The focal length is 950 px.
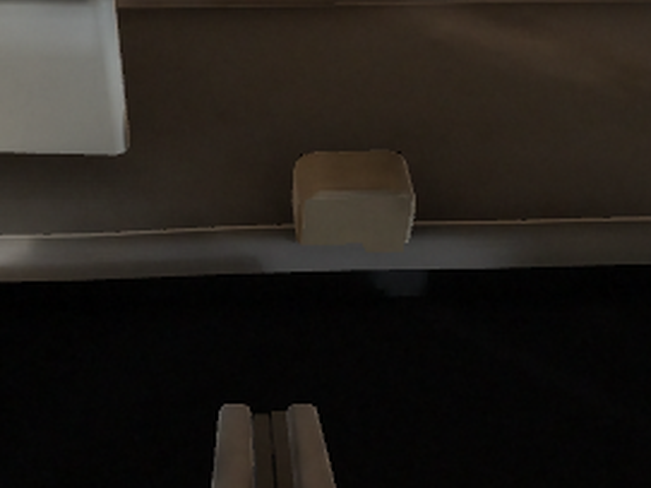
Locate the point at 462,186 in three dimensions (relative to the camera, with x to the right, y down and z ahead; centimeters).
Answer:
(2.6, -1.1, 18.7)

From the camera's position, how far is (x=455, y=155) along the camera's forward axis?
0.195m

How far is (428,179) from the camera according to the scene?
188mm

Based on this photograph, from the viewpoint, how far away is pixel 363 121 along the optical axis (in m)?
0.203

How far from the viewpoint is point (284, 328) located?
0.312m

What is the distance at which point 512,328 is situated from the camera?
12.59 inches

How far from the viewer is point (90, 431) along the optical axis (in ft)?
0.921

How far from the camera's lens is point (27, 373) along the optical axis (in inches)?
11.46

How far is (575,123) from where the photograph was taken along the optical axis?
20.7cm

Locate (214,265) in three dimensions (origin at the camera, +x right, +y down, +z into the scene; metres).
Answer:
(-0.019, 0.004, 0.165)

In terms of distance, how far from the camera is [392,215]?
0.162 metres

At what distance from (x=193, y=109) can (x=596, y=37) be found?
0.336 feet

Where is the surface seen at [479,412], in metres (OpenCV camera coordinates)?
(0.046, 0.051, 0.298)

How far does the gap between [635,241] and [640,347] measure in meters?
0.158

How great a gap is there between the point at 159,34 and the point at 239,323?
0.114 m

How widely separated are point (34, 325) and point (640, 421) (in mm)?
191
